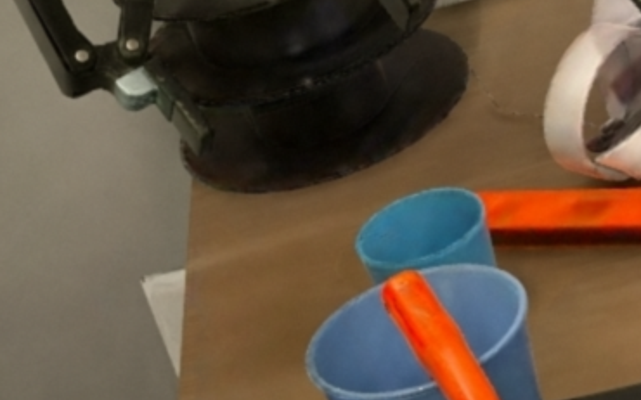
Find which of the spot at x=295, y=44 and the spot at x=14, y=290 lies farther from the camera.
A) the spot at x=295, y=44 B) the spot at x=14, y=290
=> B) the spot at x=14, y=290
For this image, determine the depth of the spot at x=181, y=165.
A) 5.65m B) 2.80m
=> B) 2.80m
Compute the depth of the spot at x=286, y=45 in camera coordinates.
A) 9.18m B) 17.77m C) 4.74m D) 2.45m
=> D) 2.45m
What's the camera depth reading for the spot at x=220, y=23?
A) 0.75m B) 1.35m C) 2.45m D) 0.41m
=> C) 2.45m
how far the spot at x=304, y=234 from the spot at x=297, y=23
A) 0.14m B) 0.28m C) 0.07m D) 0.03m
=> A) 0.14m
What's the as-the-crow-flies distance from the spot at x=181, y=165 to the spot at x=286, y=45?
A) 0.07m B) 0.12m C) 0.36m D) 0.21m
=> C) 0.36m
